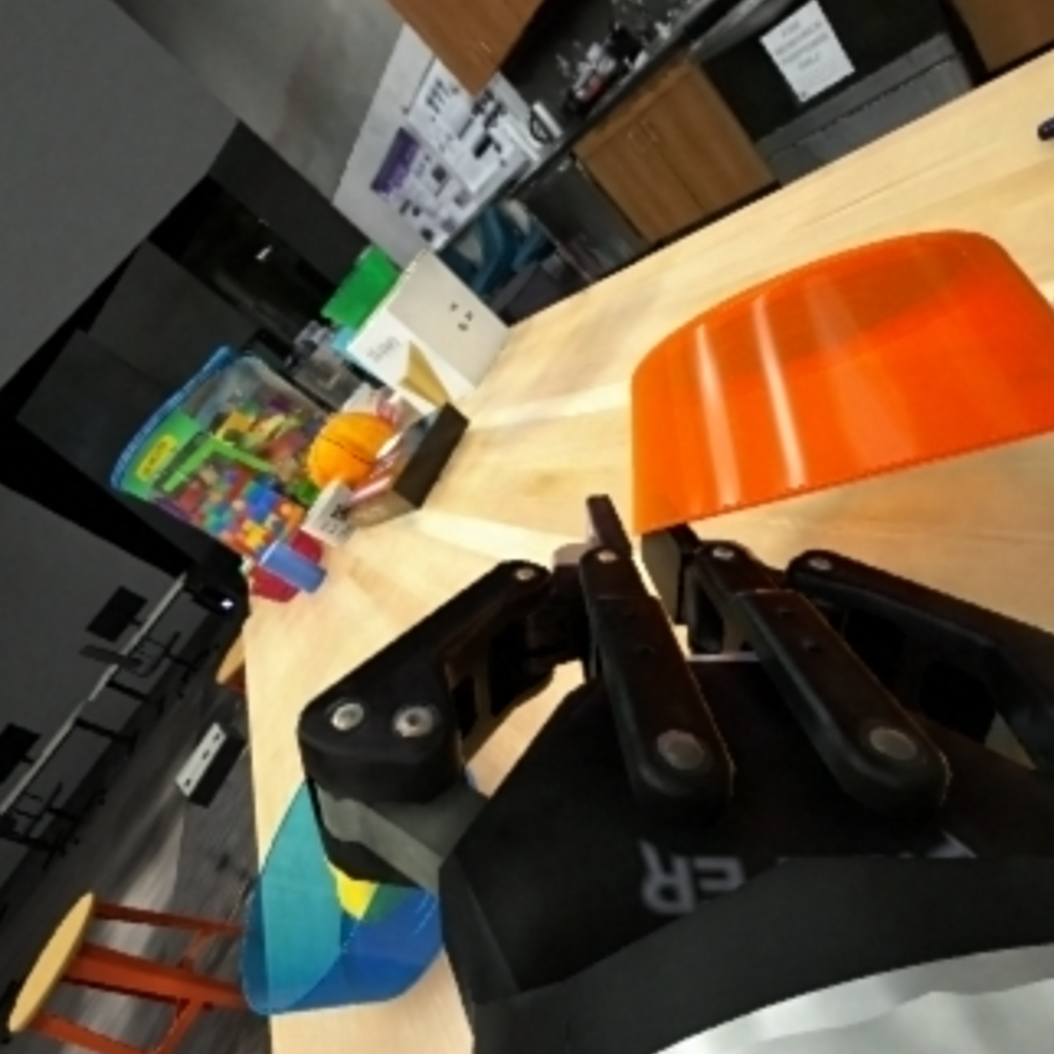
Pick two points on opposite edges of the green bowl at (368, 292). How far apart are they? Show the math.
True size ≈ 10.9 cm
Opposite edges: (337, 324), (389, 258)
Size in pixels = √((389 - 337)² + (324 - 258)²) = 84 px
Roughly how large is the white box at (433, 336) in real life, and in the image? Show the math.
True size ≈ 15.7 cm
Opposite edges: (386, 297), (484, 379)
Size in pixels = √((484 - 386)² + (379 - 297)²) = 128 px
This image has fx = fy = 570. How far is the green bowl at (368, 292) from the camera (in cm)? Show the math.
Distance from the camera = focal length · true size / size in pixels = 570 · 10.9 / 84 = 74.0 cm
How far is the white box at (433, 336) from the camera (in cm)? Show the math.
Distance from the camera = focal length · true size / size in pixels = 570 · 15.7 / 128 = 69.9 cm
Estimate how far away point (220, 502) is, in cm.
85.3
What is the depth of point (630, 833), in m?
0.065
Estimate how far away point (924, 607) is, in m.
0.102
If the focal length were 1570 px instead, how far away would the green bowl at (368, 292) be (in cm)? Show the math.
Distance from the camera = focal length · true size / size in pixels = 1570 · 10.9 / 84 = 203.7 cm
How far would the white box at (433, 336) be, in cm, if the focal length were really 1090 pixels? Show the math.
Distance from the camera = focal length · true size / size in pixels = 1090 · 15.7 / 128 = 133.7 cm
